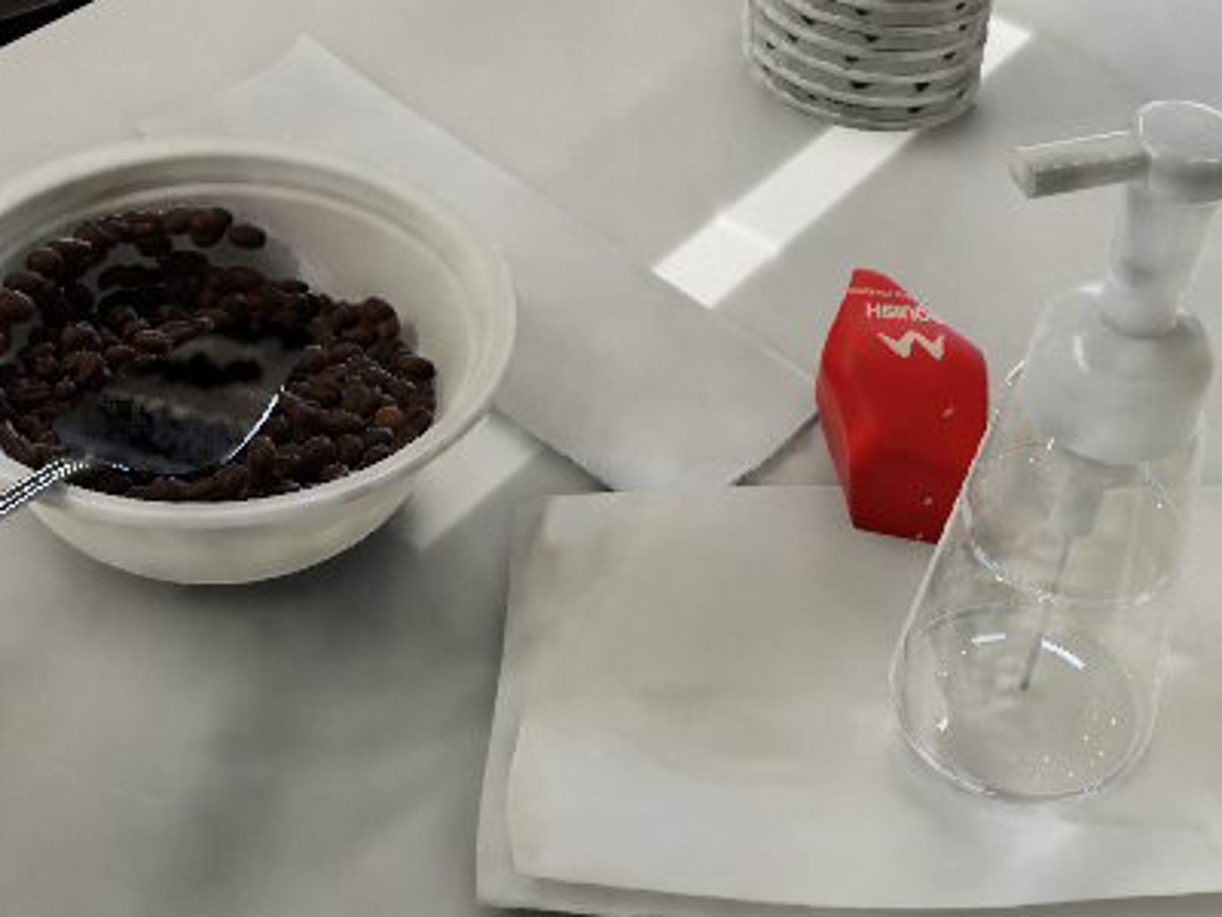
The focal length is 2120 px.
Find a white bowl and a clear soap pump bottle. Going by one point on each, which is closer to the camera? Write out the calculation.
White bowl: pixel (438, 252), depth ≈ 59.1 cm
Clear soap pump bottle: pixel (1073, 551), depth ≈ 48.5 cm
Compare the depths: 48.5 < 59.1
Answer: clear soap pump bottle
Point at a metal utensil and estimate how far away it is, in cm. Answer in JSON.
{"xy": [197, 420], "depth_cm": 55.0}
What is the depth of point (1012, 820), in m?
0.533
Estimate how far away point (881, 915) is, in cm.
50.8
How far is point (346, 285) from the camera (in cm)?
61.0
